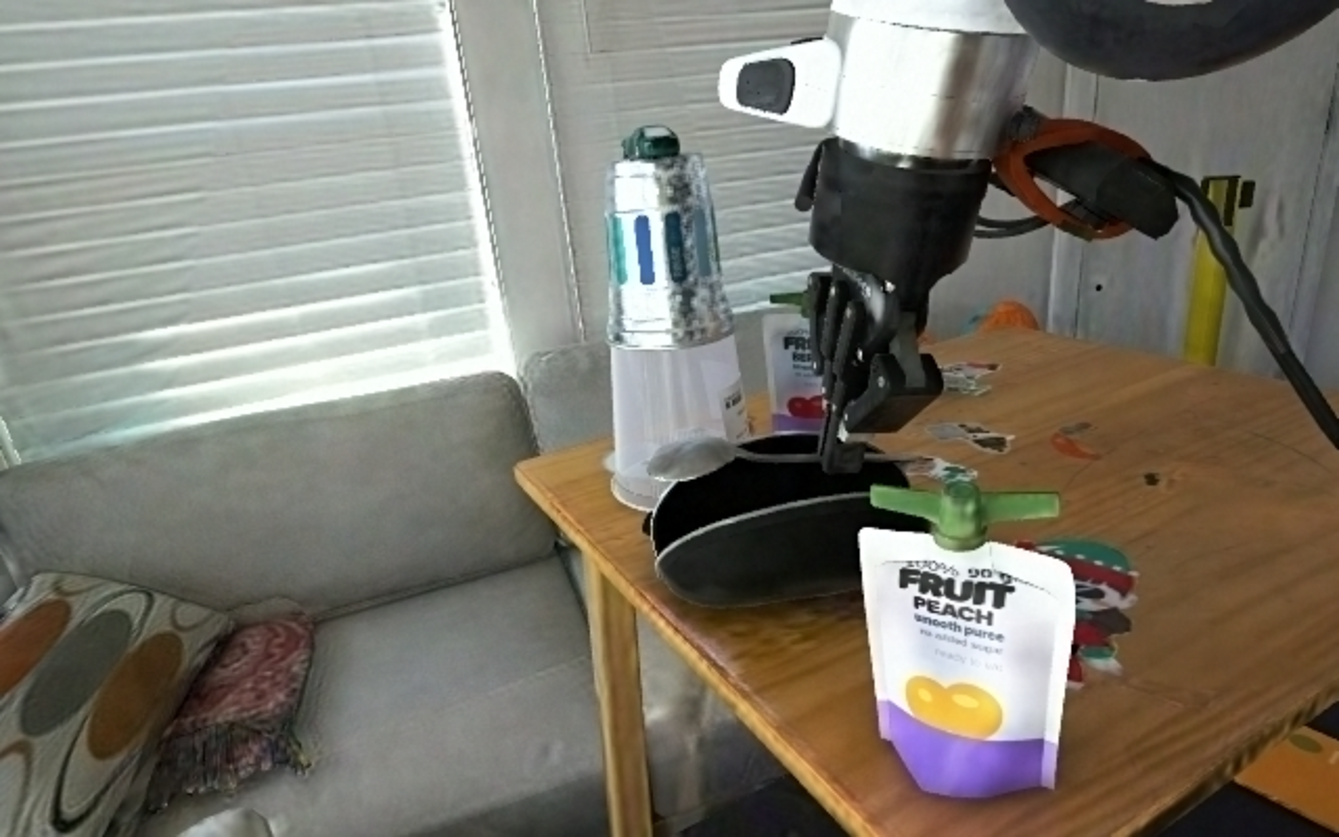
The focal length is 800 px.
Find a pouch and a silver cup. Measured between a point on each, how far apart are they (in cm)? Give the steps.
Pouch: at (944, 666), depth ≈ 31.3 cm
Silver cup: at (664, 270), depth ≈ 52.8 cm
Difference in the image plane ≈ 22.4 cm
Depth difference = 52.8 - 31.3 = 21.5 cm
Total distance = √(difference in the image plane² + depth difference²) = √(22.4² + 21.5²) = 31.0 cm
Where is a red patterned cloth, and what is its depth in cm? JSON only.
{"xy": [254, 679], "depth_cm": 123.9}
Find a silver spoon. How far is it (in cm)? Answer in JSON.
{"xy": [681, 457], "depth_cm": 43.7}
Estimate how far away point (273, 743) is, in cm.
115.4
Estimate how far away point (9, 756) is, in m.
0.95
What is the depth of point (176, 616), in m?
1.26
